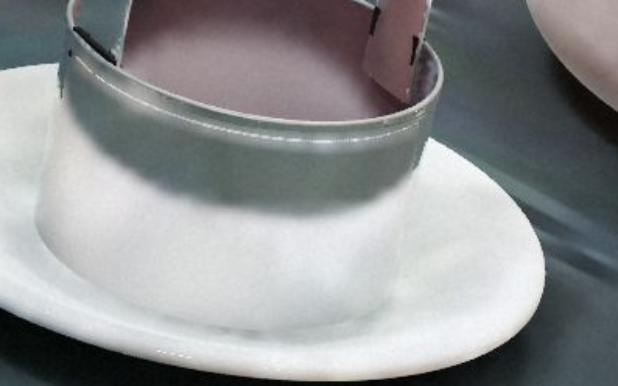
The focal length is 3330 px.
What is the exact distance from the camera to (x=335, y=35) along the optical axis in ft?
1.662

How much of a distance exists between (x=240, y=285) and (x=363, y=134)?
0.028m

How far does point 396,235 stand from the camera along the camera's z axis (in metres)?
0.482

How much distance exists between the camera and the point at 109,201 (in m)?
0.469

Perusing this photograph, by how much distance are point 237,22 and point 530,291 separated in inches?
2.53

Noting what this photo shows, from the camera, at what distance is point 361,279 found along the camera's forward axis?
47.8cm

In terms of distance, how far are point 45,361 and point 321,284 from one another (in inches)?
1.61

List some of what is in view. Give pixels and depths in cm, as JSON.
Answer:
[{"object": "metal ring", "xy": [190, 187], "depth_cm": 46.2}]

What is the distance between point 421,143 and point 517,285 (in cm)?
2.6

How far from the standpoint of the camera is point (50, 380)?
0.457 metres

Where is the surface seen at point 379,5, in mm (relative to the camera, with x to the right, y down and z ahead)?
(10, -28, 500)

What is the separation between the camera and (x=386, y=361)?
45.5cm

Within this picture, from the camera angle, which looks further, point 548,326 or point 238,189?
point 548,326

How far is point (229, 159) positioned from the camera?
46.0 cm

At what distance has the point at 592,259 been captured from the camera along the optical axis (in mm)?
525

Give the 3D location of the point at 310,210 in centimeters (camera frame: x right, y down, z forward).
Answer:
(0.0, 0.2, 46.5)

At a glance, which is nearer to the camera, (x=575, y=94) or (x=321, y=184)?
(x=321, y=184)

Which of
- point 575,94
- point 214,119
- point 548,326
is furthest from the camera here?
point 575,94
